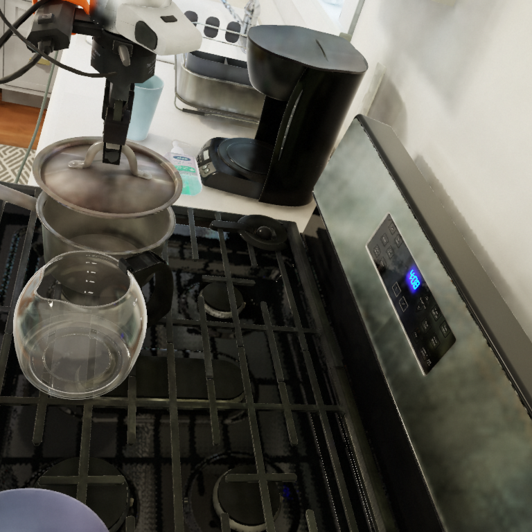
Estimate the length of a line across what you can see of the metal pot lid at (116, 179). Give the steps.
Physical span ≈ 19.5 cm
Edge pixels: (31, 165), (182, 190)
Span in the image = √((182 - 31)² + (190 - 165)²) = 153 px
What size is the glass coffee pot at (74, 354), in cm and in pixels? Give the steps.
Physical span ≈ 17.5 cm
Edge pixels: (92, 251), (94, 397)
Span in the image = √((94 - 92)² + (397 - 251)²) = 146 px
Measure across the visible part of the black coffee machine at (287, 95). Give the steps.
Physical span ≈ 36.2 cm
Edge pixels: (246, 196), (315, 30)
Span in the image = √((315 - 246)² + (196 - 30)²) = 180 px
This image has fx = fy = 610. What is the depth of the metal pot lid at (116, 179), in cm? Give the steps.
Depth = focal length · physical span / span in the image = 610 · 19.5 / 153 = 77.7 cm
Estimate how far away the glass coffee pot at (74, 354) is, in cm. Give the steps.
Depth = focal length · physical span / span in the image = 610 · 17.5 / 146 = 73.1 cm
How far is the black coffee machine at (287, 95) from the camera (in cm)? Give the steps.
Depth = focal length · physical span / span in the image = 610 · 36.2 / 180 = 122.7 cm
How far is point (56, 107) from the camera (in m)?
1.32
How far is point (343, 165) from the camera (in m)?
1.05
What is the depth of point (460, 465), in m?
0.66
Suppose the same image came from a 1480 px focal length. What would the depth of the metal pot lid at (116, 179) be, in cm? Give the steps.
Depth = focal length · physical span / span in the image = 1480 · 19.5 / 153 = 188.6 cm
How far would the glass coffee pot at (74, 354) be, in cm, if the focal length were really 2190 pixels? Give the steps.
Depth = focal length · physical span / span in the image = 2190 · 17.5 / 146 = 262.5 cm
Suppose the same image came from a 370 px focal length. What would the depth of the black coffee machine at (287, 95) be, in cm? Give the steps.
Depth = focal length · physical span / span in the image = 370 · 36.2 / 180 = 74.4 cm
